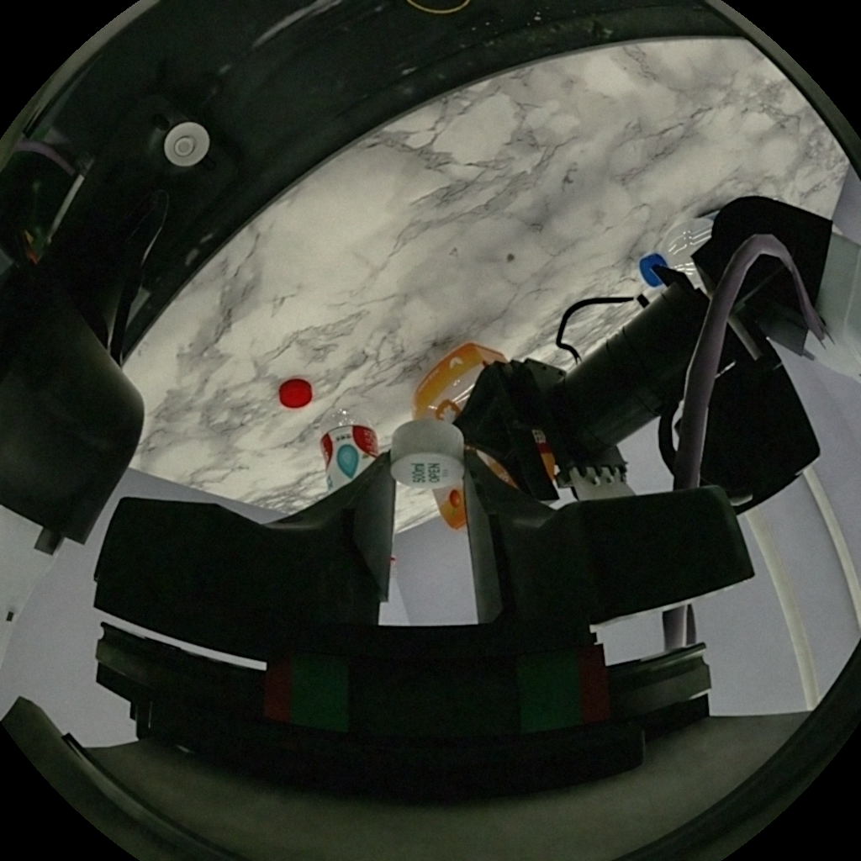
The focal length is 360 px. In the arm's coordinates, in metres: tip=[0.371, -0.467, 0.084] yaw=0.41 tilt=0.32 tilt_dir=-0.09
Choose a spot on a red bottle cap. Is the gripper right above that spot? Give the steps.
Red bottle cap: at (298, 399)
Going straight down, the gripper lands at: (360, 251)
Error right in the picture: about -0.088 m
Error up in the picture: about -0.121 m
Picture right, in the arm's axes = (cos(yaw), sin(yaw)) = (cos(0.41), sin(0.41)) = (0.917, 0.399)
Picture up, in the arm's axes = (-sin(yaw), cos(yaw)) = (-0.399, 0.917)
Move = error right * picture right + error up * picture up = -0.088 * (0.917, 0.399) + (-0.121) * (-0.399, 0.917) = (-0.032, -0.146) m
Target = tip + move = (0.371, -0.467) + (-0.032, -0.146) = (0.339, -0.613) m
Length of the move = sqrt((-0.032)^2 + (-0.146)^2) = 0.149 m
Lined up (within 0.02 m)? 0.149 >= 0.02, so no
